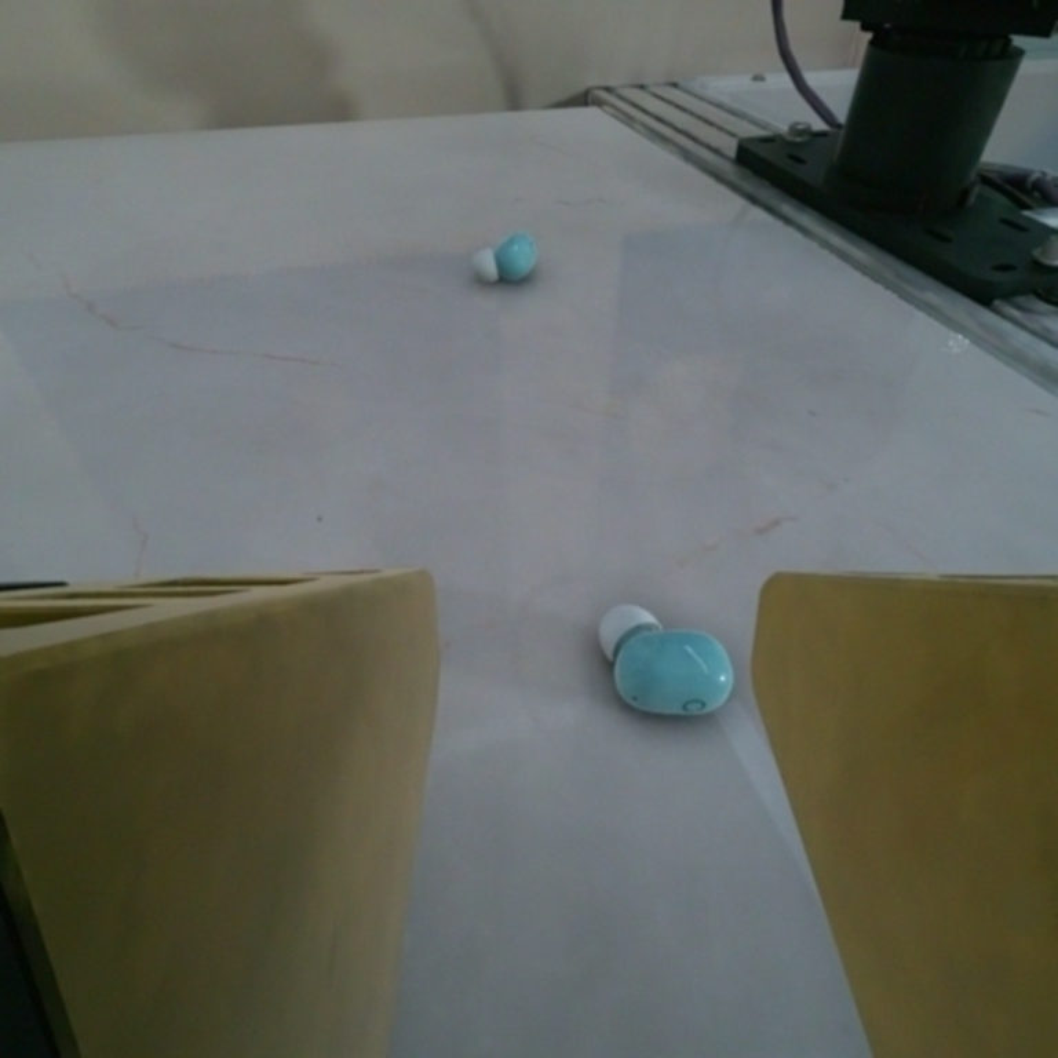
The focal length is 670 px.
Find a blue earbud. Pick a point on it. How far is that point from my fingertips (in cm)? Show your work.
Where the fingertips would meet: at (599, 622), depth ~ 7.8 cm
Blue earbud: at (648, 652), depth ~ 12.2 cm
Forward = object depth - fingertip depth = 12.2 - 7.8 = 4.4 cm
Right of the fingertips ~ 1.4 cm
Down from the fingertips ~ 1.2 cm
Straight-line distance = sqrt(forward**2 + right**2 + down**2) = sqrt(4.4**2 + 1.4**2 + 1.2**2) = 4.8 cm
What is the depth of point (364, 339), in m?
0.237
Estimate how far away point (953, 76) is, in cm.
27.4
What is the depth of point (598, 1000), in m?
0.096
